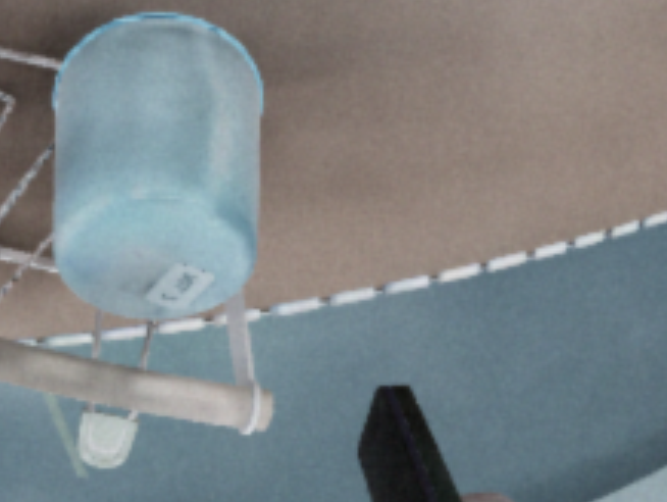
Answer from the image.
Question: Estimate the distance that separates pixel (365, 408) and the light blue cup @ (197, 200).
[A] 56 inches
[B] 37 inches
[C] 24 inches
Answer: A

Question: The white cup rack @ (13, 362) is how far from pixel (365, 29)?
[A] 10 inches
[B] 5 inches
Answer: A

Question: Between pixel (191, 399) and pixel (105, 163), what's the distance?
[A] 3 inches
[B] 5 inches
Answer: A

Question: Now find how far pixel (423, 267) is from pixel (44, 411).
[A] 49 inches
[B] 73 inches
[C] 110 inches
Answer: A

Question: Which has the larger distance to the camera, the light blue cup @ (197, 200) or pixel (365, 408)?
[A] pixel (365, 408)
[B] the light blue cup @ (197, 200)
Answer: A

